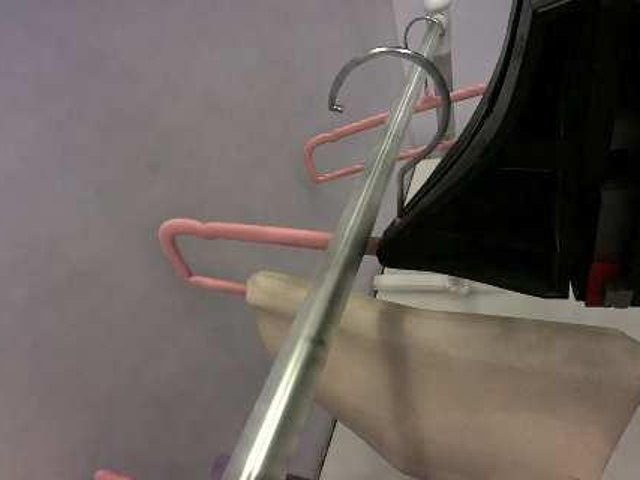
Can you tell how much farther the camera is from the empty pink hanger located at (x=355, y=128) than from the spot at (x=589, y=38), in millimetres? 343
Can you tell how much farther the camera is from the spot at (x=358, y=420) than from the spot at (x=490, y=224), in millimetres? 120
Can you tell how much farther the camera is from the spot at (x=405, y=258) than from the spot at (x=269, y=393), in millimetres? 64
I want to know how far the empty pink hanger located at (x=355, y=128) is from the spot at (x=490, y=224). (in millimetres) 312
Is the gap between the camera and the spot at (x=297, y=323) smaller than 71 millimeters? No
Give me the range from the camera to the spot at (x=541, y=251). (in millimetres) 111
